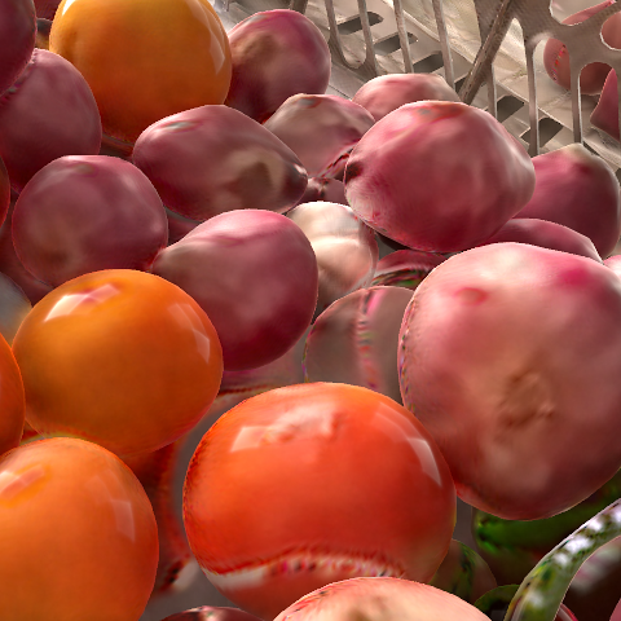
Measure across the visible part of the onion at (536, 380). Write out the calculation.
True size ≈ 4.9 cm
Edge pixels: (460, 253), (600, 486)
Apparent size = sqrt((600 - 460)^2 + (486 - 253)^2) = 272 px
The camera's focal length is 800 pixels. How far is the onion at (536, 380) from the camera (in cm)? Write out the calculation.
Distance from the camera = focal length * true size / apparent size = 800 * 4.9 / 272 = 14.4 cm
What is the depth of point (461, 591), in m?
0.16
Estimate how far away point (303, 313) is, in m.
0.19
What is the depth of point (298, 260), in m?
0.19
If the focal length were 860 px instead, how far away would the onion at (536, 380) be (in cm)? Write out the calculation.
Distance from the camera = focal length * true size / apparent size = 860 * 4.9 / 272 = 15.5 cm
